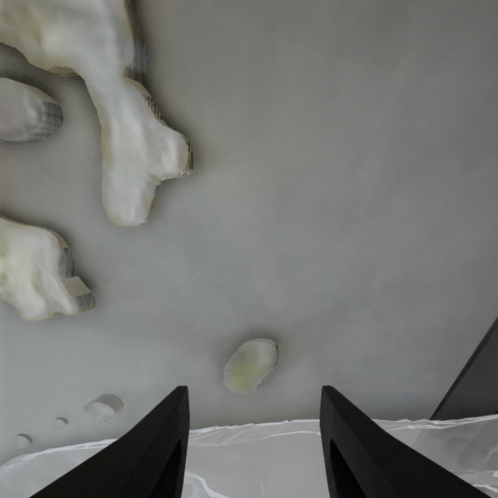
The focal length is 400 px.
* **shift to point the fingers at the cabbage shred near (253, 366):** Left 0 mm / up 2 mm.
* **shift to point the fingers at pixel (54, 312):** Left 59 mm / up 26 mm.
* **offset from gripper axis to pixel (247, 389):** Left 2 mm / down 11 mm.
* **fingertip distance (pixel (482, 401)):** 89 mm.
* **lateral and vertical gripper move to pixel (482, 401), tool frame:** Right 84 mm / down 19 mm.
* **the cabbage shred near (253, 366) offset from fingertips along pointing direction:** 15 mm.
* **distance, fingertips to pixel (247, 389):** 23 mm.
